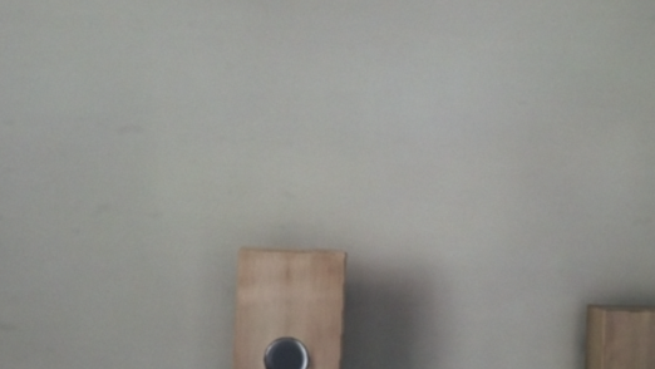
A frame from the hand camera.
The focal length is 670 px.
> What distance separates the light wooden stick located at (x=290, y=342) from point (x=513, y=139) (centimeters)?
roughly 6.5 centimeters
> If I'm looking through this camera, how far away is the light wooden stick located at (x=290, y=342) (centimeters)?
That's 10.5 centimeters.
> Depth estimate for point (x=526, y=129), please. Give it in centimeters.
It's roughly 14.0 centimeters from the lens.
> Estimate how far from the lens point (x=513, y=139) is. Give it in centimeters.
14.0 centimeters from the camera.
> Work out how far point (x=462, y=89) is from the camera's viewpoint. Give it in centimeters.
The camera is 13.9 centimeters from point (x=462, y=89).
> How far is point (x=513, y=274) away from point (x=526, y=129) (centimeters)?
3.0 centimeters or so.
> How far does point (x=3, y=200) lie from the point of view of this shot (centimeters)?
Roughly 13.2 centimeters from the viewpoint.
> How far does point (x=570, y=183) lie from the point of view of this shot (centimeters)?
About 14.0 centimeters from the camera.
